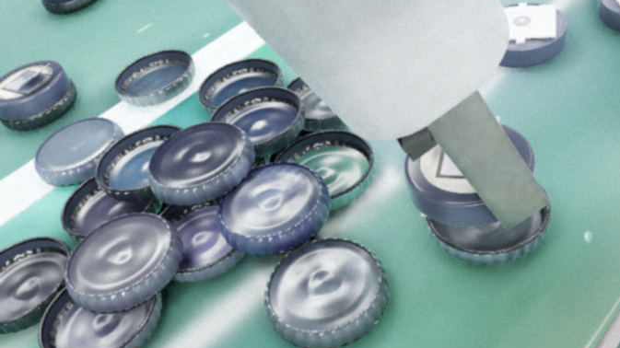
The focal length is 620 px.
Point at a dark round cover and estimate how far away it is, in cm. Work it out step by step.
Location: (221, 153)
Edge pixels: (151, 188), (250, 139)
Size in pixels = √((250 − 151)² + (188 − 139)²) = 110 px
Real size ≈ 5.5 cm
Depth = focal length × real size ÷ size in pixels = 620 × 5.5 ÷ 110 = 31.0 cm
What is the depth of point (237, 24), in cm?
48.4
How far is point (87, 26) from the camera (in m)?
0.534
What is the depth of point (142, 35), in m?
0.502
